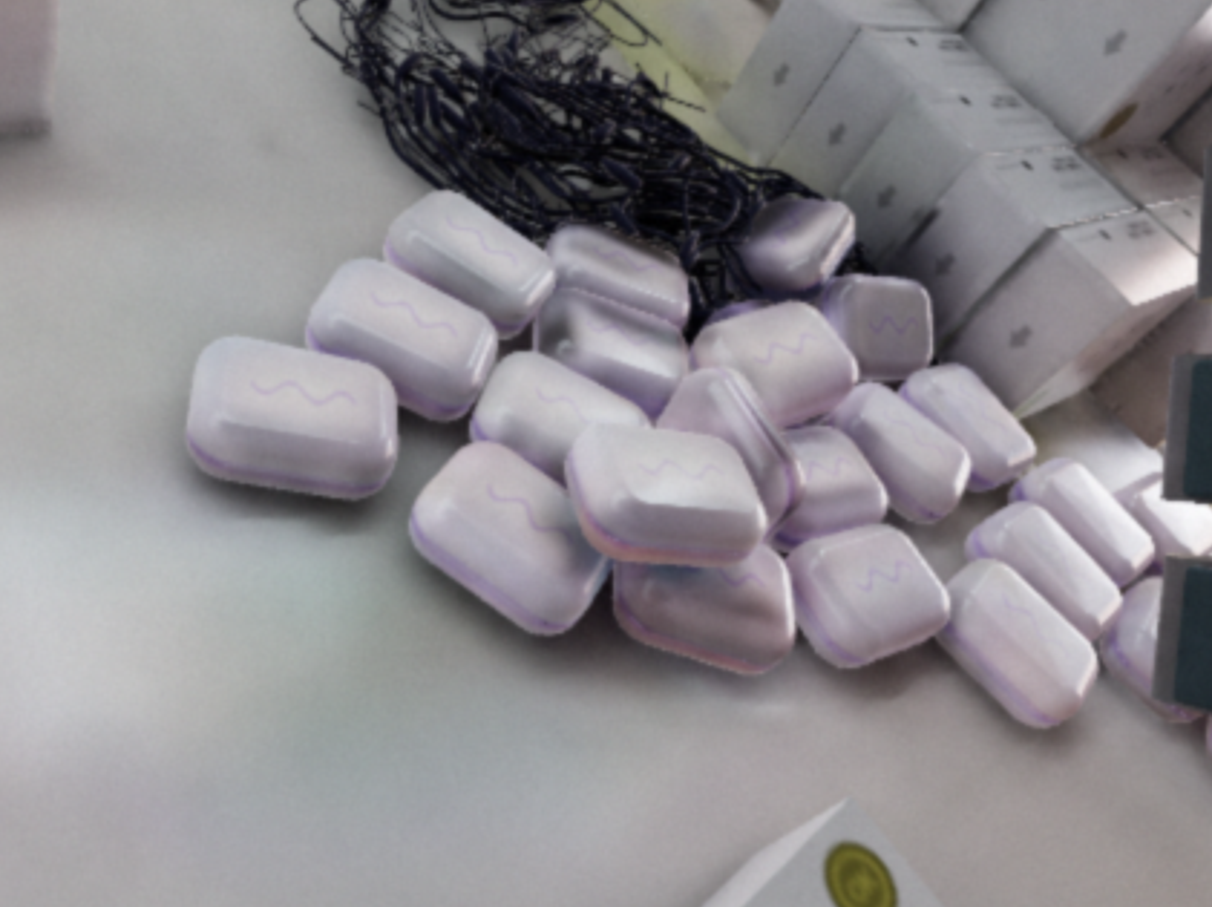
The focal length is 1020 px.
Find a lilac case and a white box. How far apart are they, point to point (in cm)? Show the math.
Lilac case: pixel (430, 338), depth: about 34.4 cm
White box: pixel (948, 249), depth: about 48.2 cm
Difference across the image: about 23.9 cm
Depth difference = 48.2 - 34.4 = 13.8 cm
Distance = sqrt(difference across the image^2 + depth difference^2) = sqrt(23.9^2 + 13.8^2) = 27.6 cm
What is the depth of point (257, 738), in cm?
26.5
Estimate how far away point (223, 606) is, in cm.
28.3
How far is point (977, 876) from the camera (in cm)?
33.3
